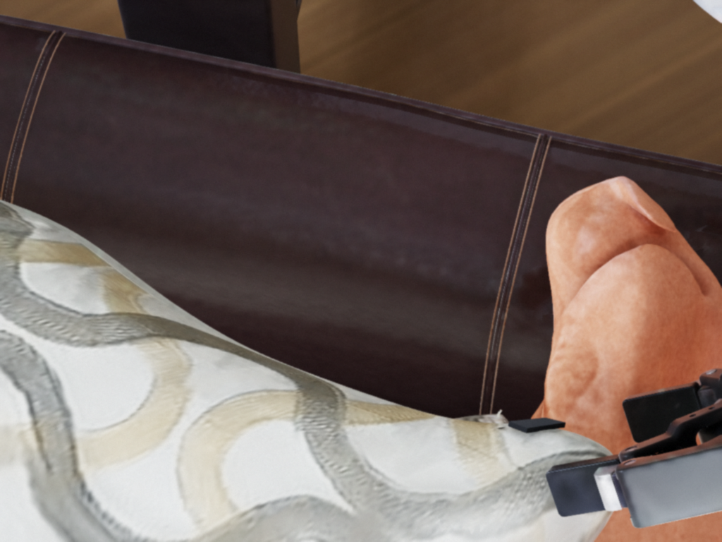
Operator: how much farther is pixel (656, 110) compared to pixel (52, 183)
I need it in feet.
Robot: Approx. 2.3 feet
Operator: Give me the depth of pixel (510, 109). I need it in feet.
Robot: Approx. 7.3 feet
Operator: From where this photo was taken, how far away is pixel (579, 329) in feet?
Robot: Approx. 4.5 feet
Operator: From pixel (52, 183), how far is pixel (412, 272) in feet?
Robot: Approx. 0.6 feet
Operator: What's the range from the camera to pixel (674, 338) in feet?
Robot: Approx. 4.5 feet
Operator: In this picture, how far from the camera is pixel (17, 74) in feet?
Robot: Approx. 5.0 feet
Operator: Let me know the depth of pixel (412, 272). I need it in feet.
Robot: Approx. 5.0 feet
